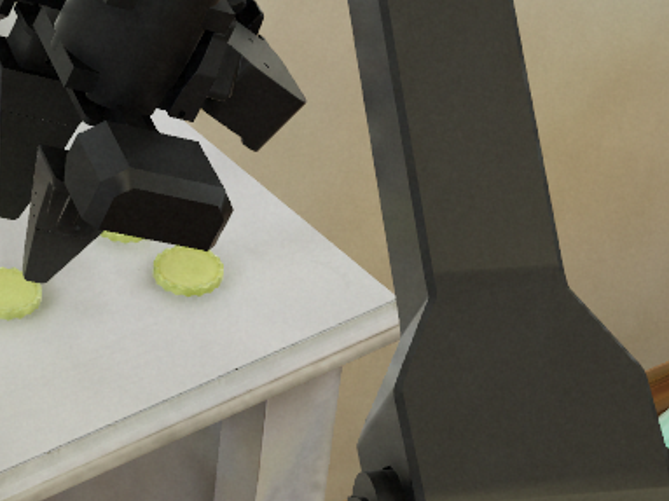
(1) Is the surface at x=331, y=88 more remote from the camera than the surface at x=175, y=405?
Solution: yes
(2) Taking depth into account, what's the distance between the yellow chip at pixel x=21, y=295 and the surface at x=455, y=323 in centimetres? No need to be exact. Don't use digits.
Solution: forty-nine centimetres
(3) How long would a straight line from the surface at x=565, y=219 to the surface at x=175, y=405 be in centimetres? No need to be exact. Don't use digits.
Solution: eighty-five centimetres
(4) Which of the surface at x=565, y=219 and the yellow chip at pixel x=21, y=295 is at the front, depth-wise?
Solution: the yellow chip at pixel x=21, y=295
(5) Guess how far the surface at x=259, y=269 is from the lens. [centimetres] No need to be exact. Don't use digits.
Solution: one hundred eighteen centimetres
(6) Would you say the surface at x=255, y=199 or the surface at x=303, y=203 is farther from the camera?
Solution: the surface at x=303, y=203
(7) Estimate depth: the surface at x=455, y=323. [centimetres] No need to be exact. Don't use digits.
Solution: sixty-eight centimetres
